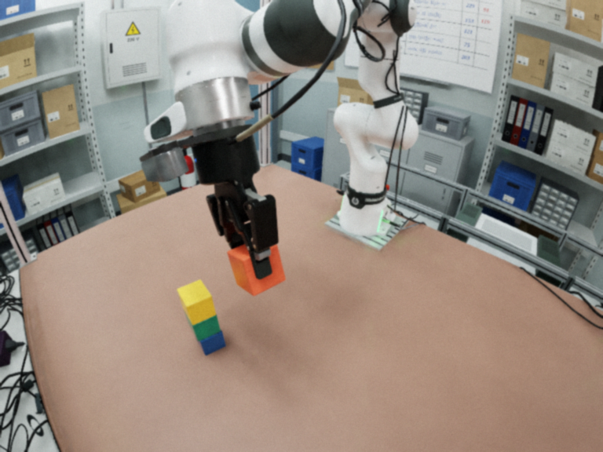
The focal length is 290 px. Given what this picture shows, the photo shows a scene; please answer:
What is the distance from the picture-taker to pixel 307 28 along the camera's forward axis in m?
0.245

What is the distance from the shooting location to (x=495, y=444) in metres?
0.349

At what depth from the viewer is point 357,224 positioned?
89.5cm

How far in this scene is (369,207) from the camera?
0.865 m

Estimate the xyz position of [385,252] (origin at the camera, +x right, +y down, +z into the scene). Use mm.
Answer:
(249, 78, 850)

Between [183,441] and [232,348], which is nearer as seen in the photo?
[183,441]

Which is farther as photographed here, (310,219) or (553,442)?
(310,219)

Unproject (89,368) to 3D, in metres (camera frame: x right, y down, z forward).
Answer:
(-0.445, 0.299, 0.452)

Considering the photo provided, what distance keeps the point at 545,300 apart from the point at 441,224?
666mm

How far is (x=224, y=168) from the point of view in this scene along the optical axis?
29.9 centimetres

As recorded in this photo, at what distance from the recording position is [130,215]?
0.969 meters

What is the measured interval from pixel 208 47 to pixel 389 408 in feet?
1.992

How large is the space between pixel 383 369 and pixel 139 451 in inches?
18.94

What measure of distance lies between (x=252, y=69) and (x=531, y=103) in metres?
1.877

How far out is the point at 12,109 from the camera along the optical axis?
1033 millimetres

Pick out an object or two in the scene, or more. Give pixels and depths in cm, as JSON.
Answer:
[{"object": "yellow block", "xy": [196, 305], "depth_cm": 45.9}, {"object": "green block", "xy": [210, 327], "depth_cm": 50.5}, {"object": "orange block", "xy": [244, 273], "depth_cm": 34.8}]

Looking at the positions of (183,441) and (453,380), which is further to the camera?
(453,380)

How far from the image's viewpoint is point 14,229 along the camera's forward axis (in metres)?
0.615
